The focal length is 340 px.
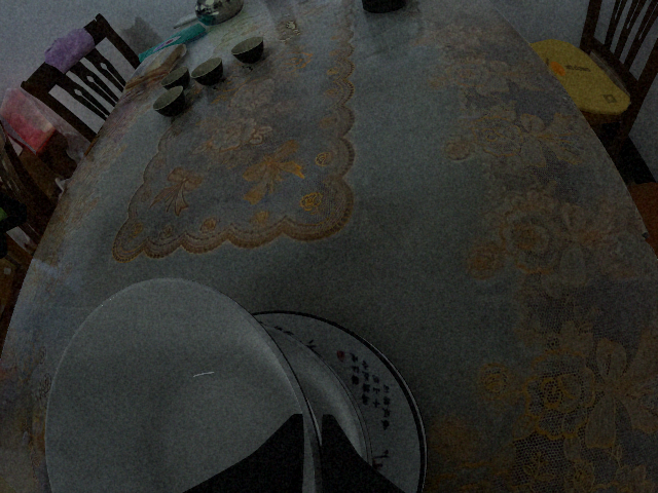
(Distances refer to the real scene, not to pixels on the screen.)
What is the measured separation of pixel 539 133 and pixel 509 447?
0.970 ft

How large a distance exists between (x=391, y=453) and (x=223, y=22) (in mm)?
976

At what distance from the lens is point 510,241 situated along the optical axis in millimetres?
246

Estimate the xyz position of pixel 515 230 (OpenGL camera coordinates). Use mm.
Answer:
(153, 13, -249)

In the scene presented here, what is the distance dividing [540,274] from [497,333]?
0.197 ft

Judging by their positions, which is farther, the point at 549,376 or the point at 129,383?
the point at 549,376

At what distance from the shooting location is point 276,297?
0.277 metres

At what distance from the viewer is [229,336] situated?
5.26 inches

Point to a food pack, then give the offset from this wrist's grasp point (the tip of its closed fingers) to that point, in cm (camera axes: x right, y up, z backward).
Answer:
(152, 69), offset (-38.5, 44.9, -51.2)

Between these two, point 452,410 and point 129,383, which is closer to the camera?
point 129,383

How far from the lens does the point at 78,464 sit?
0.331ft

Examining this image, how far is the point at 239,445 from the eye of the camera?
5.23 inches

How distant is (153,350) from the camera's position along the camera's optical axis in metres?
0.141

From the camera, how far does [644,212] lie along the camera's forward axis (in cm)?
47.4

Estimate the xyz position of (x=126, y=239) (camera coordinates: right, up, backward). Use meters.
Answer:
(-0.254, 0.008, -0.373)

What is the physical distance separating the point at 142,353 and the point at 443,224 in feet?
0.777

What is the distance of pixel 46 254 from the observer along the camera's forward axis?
0.428 metres

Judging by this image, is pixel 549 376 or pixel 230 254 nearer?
pixel 549 376

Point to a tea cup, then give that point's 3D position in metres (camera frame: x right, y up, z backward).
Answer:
(176, 103), at (-0.247, 0.232, -0.476)
